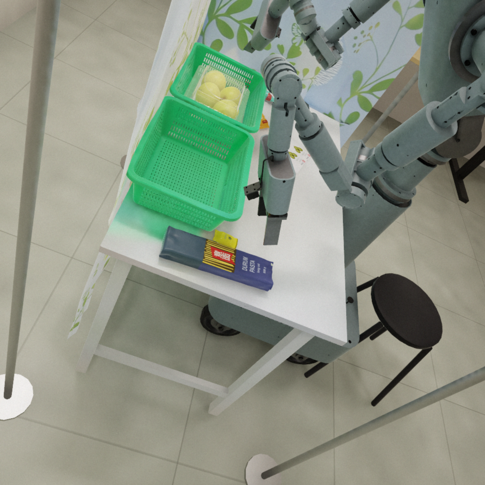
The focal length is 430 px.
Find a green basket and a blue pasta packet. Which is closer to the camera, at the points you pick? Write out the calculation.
Green basket: pixel (232, 165), depth ~ 116.8 cm
Blue pasta packet: pixel (259, 273), depth ~ 95.9 cm
Comparison: 95.9 < 116.8
Closer: blue pasta packet
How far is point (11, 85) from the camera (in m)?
2.094
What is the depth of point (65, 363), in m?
1.423
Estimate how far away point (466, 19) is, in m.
0.789
